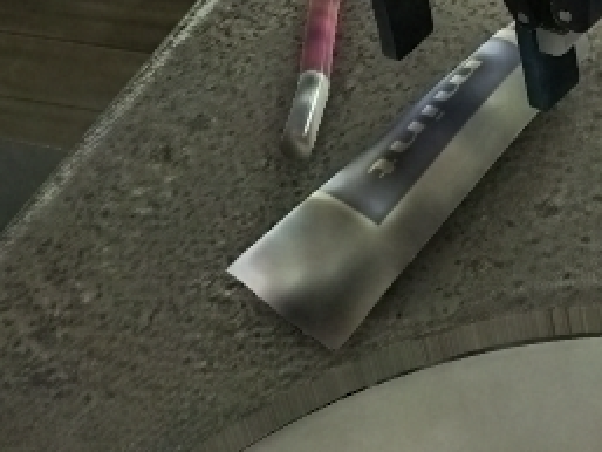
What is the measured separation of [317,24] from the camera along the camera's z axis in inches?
27.75

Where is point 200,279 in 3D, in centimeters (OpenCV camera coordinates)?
(-3.5, 1.9, 62.5)

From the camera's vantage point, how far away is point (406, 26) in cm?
64.7

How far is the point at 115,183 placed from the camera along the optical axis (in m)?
0.68

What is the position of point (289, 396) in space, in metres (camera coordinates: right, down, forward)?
(-0.004, 0.055, 0.577)

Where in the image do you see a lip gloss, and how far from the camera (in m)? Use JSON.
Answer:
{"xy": [315, 62], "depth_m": 0.687}

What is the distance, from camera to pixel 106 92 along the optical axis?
7.544 feet

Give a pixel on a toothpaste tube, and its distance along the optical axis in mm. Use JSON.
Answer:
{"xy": [462, 127], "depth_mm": 623}

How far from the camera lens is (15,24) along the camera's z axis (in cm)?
246.7

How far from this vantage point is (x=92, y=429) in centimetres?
58.2

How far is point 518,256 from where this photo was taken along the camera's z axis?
1.959ft

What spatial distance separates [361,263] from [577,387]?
0.08 meters

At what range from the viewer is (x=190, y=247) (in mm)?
639

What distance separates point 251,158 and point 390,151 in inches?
2.66
